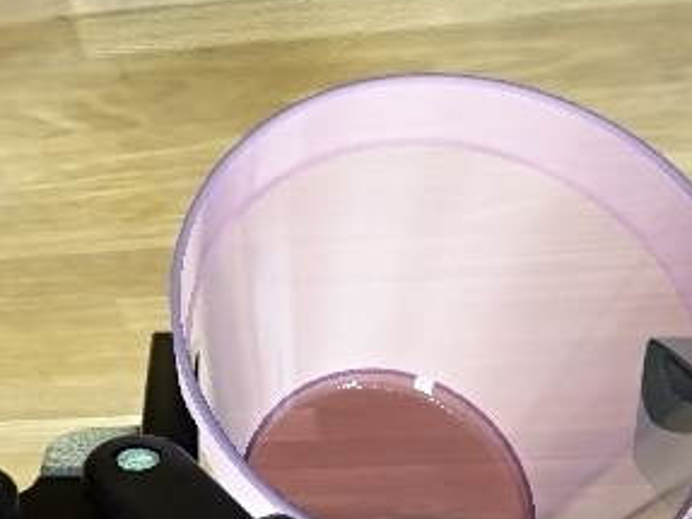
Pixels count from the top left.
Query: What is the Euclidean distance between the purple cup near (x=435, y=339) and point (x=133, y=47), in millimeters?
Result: 106 mm
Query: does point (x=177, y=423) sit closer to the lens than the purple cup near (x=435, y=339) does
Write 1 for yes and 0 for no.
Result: 1
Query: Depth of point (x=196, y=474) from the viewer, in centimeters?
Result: 11.2 cm
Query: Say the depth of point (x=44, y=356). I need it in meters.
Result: 0.369 m
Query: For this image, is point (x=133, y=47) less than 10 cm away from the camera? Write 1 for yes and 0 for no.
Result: 0
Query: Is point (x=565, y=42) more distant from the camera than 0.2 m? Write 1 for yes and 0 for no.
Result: 1
